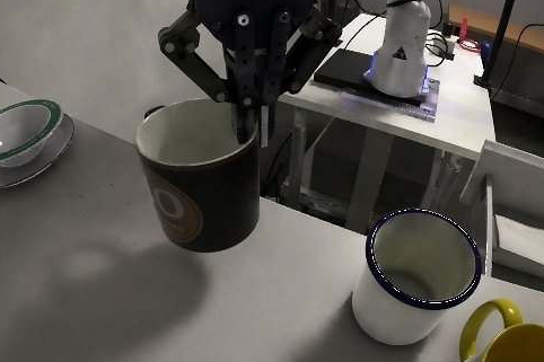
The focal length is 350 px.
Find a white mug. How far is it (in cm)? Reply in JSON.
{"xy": [433, 253], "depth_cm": 26.3}
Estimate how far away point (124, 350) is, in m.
0.232
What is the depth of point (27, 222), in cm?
33.5
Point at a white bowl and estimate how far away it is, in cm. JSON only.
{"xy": [20, 122], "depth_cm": 45.7}
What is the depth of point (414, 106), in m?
0.826
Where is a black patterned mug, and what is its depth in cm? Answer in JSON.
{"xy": [183, 153], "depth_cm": 29.9}
